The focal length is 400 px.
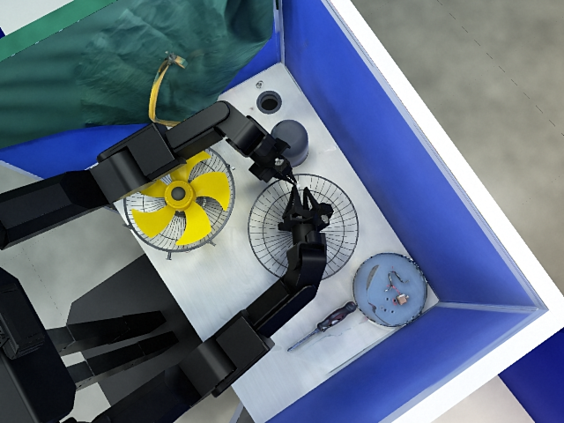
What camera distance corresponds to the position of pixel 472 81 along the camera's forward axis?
6.529 feet

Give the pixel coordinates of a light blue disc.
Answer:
[367,279]

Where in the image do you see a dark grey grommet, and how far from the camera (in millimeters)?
[275, 95], 1219 millimeters

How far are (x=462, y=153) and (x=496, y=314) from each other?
53.53 inches

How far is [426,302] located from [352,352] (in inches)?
9.49

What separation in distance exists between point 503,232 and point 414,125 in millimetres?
222

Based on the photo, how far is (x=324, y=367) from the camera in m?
1.066

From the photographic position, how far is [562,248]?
182.0 centimetres

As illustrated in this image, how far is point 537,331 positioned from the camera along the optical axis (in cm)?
60.0

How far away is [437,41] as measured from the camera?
2038mm

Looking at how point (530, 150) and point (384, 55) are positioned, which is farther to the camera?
point (530, 150)

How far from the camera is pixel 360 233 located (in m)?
1.130

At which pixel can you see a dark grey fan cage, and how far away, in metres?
[167, 250], 1.021 metres

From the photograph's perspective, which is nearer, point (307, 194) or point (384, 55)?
point (384, 55)

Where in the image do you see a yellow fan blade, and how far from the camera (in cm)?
(207, 184), 104.8 cm

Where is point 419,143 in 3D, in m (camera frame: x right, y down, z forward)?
(0.240, -0.120, 0.707)

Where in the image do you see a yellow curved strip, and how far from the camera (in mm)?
(172, 56), 910 mm

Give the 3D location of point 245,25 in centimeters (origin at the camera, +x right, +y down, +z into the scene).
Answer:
(-8.0, -40.8, 88.7)

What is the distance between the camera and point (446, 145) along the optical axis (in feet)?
2.166

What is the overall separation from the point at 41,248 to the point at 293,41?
1586 mm

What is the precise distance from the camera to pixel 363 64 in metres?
0.741

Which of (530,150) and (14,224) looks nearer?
(14,224)
